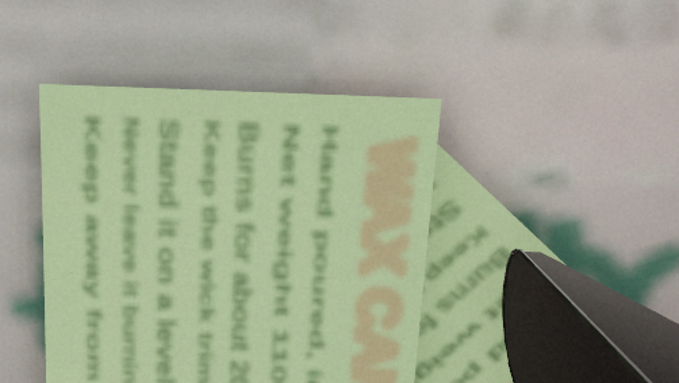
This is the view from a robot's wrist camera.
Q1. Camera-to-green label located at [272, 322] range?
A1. Maybe 10.6 centimeters.

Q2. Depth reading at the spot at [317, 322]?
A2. Roughly 10.6 centimeters.

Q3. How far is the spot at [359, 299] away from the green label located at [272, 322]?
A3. My estimate is 0.8 centimeters.

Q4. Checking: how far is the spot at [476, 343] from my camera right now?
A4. It's roughly 11.1 centimeters from the lens.

